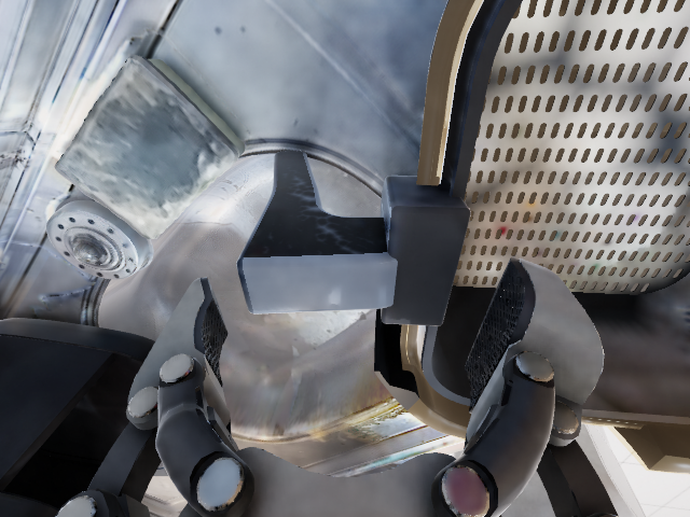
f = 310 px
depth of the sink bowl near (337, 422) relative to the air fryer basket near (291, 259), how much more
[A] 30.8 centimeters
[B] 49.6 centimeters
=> A
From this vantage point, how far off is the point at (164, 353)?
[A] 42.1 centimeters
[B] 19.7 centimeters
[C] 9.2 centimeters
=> C
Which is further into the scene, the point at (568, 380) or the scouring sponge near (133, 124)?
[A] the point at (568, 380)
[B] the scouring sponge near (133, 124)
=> B
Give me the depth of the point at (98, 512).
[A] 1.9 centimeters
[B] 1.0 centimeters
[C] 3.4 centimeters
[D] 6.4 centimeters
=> D
